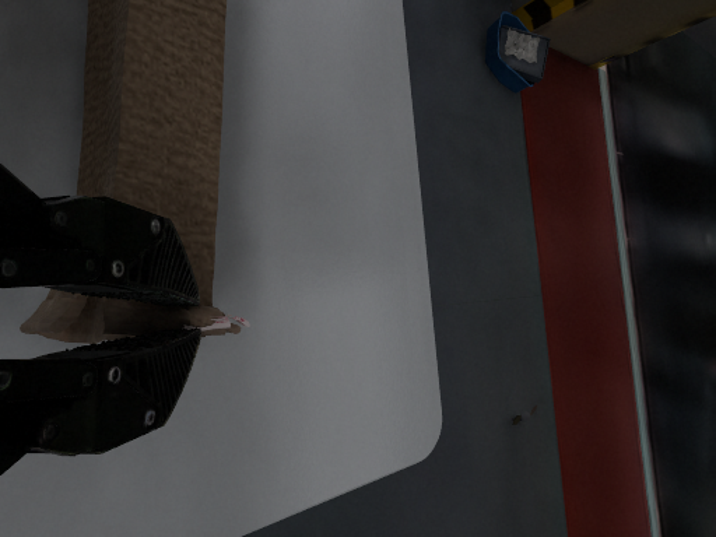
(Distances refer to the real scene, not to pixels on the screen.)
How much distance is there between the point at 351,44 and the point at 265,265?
0.231m

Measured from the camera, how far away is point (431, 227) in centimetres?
161.3

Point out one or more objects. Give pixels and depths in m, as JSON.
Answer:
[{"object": "blue bin", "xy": [491, 56], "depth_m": 1.862}]

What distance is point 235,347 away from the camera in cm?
32.9

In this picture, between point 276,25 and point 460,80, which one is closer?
point 276,25

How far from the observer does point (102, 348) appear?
0.145 metres

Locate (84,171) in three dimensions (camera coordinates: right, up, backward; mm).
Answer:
(-151, 54, -246)

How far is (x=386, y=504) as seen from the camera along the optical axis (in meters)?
1.376

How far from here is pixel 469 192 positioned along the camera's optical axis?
5.780 ft

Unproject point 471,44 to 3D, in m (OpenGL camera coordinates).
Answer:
(0.475, 0.936, -1.864)

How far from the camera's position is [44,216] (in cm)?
10.4

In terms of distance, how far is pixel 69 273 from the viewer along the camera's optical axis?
0.360 ft

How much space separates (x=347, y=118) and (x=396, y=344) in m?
0.215

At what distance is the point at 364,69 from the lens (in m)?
0.428

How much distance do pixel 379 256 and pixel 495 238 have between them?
1525mm

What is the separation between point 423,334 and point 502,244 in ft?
5.017

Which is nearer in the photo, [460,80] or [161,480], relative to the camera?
[161,480]

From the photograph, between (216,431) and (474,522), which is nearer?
(216,431)
